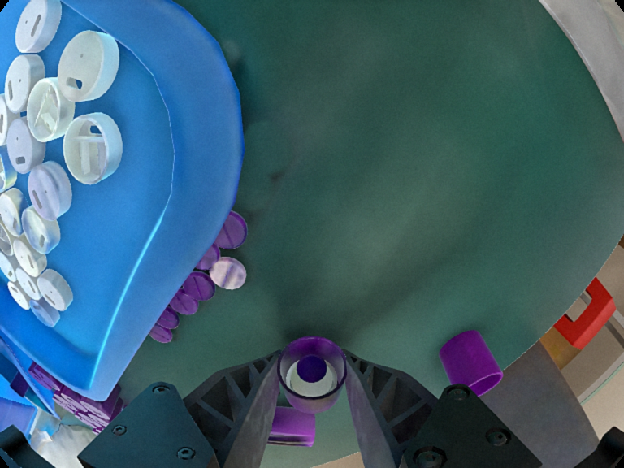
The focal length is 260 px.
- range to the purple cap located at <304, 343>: 104 millimetres.
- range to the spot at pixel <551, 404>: 126 millimetres.
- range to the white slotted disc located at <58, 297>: 87 millimetres.
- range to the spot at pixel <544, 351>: 165 millimetres.
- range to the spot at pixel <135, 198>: 75 millimetres.
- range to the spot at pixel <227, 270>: 89 millimetres.
